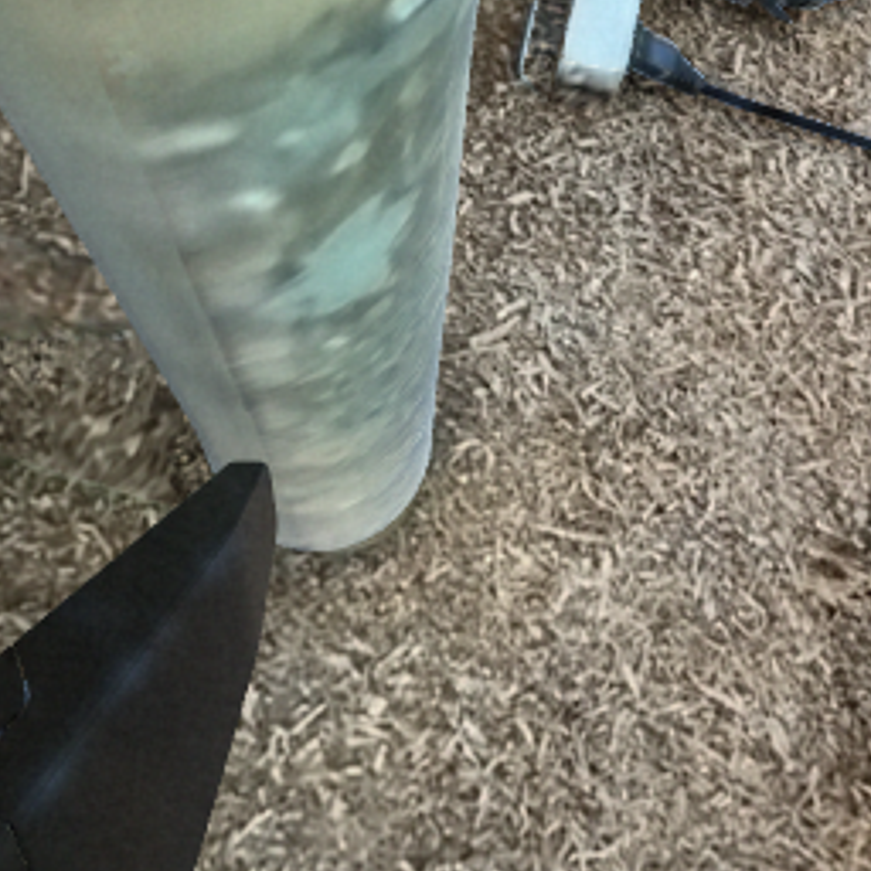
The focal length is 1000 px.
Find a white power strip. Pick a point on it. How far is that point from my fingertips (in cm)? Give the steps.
Where the fingertips would meet: at (657, 498), depth ≈ 11.4 cm
White power strip: at (576, 79), depth ≈ 44.0 cm
Ahead = object depth − fingertip depth = 44.0 − 11.4 = 32.6 cm
Right of the fingertips ≈ 1.5 cm
Down from the fingertips ≈ -13.2 cm
Straight-line distance = √(ahead² + right² + down²) = √(32.6² + 1.5² + (-13.2)²) = 35.2 cm
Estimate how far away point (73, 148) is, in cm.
12.7
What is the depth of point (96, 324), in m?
0.404
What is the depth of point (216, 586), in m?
0.093
